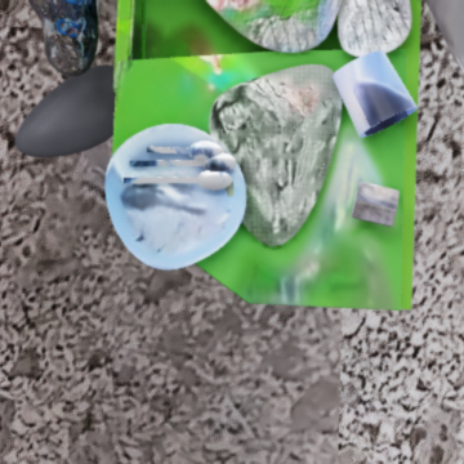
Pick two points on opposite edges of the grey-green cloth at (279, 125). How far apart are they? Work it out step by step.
Actual size: about 20.8 cm
Edge pixels: (262, 76), (310, 209)
Size in pixels = sqrt((310 - 262)^2 + (209 - 76)^2) = 141 px
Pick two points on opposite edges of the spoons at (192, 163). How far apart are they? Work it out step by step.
Actual size: about 13.0 cm
Edge pixels: (146, 160), (235, 167)
Size in pixels = sqrt((235 - 146)^2 + (167 - 160)^2) = 89 px
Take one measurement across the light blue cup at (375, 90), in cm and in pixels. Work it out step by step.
Actual size: about 8.9 cm
Edge pixels: (345, 106), (400, 78)
Size in pixels = sqrt((400 - 345)^2 + (106 - 78)^2) = 62 px
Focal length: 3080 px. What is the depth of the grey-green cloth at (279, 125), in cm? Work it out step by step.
Distance from the camera = focal length * actual size / size in pixels = 3080 * 20.8 / 141 = 454.4 cm
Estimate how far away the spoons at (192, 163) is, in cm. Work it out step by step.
Distance from the camera = focal length * actual size / size in pixels = 3080 * 13.0 / 89 = 449.9 cm
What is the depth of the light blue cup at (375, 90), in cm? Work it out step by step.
Distance from the camera = focal length * actual size / size in pixels = 3080 * 8.9 / 62 = 442.1 cm
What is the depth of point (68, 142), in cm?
510.2
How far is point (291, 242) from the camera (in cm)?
452.0
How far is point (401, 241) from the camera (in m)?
4.526
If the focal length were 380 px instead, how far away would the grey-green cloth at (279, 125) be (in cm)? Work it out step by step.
Distance from the camera = focal length * actual size / size in pixels = 380 * 20.8 / 141 = 56.1 cm
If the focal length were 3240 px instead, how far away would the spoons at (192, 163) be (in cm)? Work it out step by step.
Distance from the camera = focal length * actual size / size in pixels = 3240 * 13.0 / 89 = 473.3 cm
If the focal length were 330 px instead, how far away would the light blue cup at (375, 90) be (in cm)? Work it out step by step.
Distance from the camera = focal length * actual size / size in pixels = 330 * 8.9 / 62 = 47.4 cm
